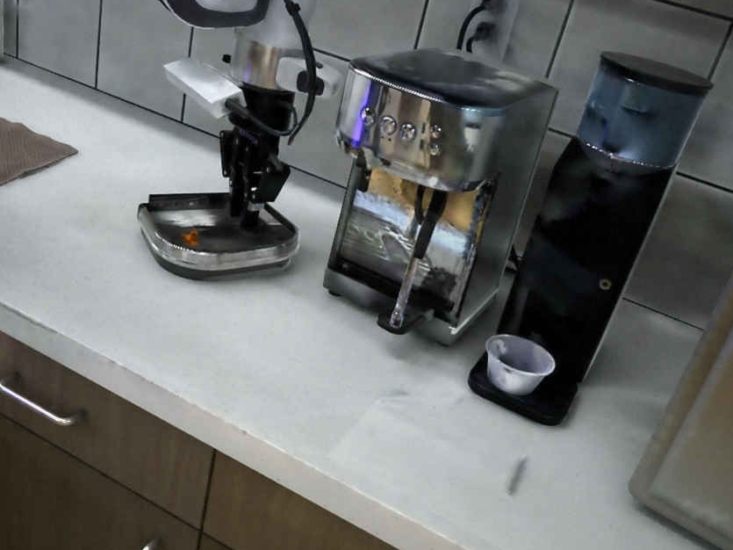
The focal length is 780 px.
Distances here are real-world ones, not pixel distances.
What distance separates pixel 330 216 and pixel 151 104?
1.545ft

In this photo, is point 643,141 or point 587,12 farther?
point 587,12

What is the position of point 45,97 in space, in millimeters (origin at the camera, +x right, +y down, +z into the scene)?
(-570, -315, 1374)

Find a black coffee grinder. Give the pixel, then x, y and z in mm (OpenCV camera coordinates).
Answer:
(583, 245), at (236, -32, 849)

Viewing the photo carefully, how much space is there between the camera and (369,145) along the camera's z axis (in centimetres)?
75.4

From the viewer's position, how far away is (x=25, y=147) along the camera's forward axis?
115.3 cm

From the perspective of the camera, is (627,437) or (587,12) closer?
(627,437)

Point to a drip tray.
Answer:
(192, 233)

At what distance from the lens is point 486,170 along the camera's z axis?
760 mm

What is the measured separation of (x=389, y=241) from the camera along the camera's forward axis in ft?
2.992

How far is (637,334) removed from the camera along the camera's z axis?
1064 millimetres

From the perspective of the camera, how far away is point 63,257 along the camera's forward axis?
90.1cm

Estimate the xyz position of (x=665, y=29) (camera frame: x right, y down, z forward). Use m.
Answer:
(0.389, -0.319, 1.018)

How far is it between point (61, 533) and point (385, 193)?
57.9 centimetres

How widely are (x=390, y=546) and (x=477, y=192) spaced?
0.375 metres

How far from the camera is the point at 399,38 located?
1.177 meters

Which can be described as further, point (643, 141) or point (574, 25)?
point (574, 25)

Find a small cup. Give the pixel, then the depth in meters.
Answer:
(512, 360), 0.873 meters

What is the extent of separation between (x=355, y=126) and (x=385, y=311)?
0.219m

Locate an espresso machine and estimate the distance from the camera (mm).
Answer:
[452, 112], 709 mm

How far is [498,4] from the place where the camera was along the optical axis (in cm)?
108.1
